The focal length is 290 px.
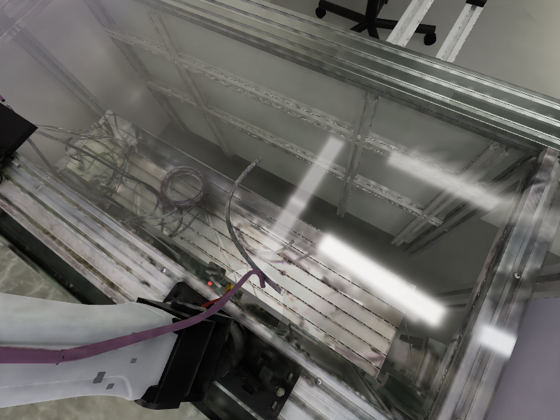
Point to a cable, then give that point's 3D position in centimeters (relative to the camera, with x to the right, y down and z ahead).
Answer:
(234, 236), at (-6.6, 3.9, 42.1)

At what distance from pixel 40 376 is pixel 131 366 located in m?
0.06

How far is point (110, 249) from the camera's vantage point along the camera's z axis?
446 millimetres

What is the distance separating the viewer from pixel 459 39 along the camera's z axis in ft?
1.66

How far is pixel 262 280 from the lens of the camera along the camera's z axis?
0.38 meters

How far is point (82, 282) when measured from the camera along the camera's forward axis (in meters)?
0.46

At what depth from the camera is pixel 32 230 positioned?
1.547 feet

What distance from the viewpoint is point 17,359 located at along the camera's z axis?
4.59 inches

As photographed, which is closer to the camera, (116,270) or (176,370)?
(176,370)

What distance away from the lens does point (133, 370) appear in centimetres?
20.7

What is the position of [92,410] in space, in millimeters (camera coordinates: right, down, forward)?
(-241, 258, 374)

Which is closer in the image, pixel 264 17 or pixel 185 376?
pixel 185 376

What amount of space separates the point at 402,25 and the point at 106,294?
670 millimetres

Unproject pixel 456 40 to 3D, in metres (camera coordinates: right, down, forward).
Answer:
(0.314, -0.301, 0.518)

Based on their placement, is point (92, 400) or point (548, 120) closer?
point (92, 400)

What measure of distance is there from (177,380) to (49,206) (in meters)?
0.42

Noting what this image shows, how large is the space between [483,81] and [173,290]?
586 millimetres

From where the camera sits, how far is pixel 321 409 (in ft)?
1.14
